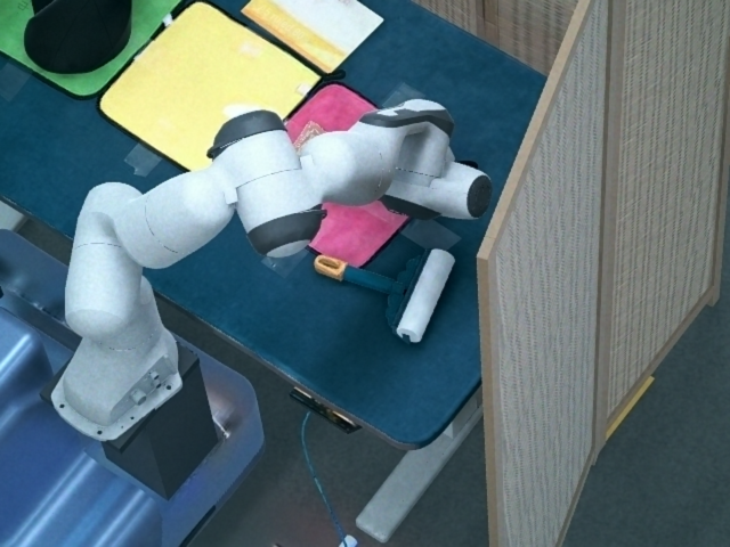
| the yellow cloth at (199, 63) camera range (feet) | 15.4 |
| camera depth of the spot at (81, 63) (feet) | 15.3 |
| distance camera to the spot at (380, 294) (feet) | 14.6 |
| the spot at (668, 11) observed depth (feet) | 13.3 |
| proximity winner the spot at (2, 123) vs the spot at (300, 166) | spot at (300, 166) |
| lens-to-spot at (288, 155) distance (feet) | 12.8 |
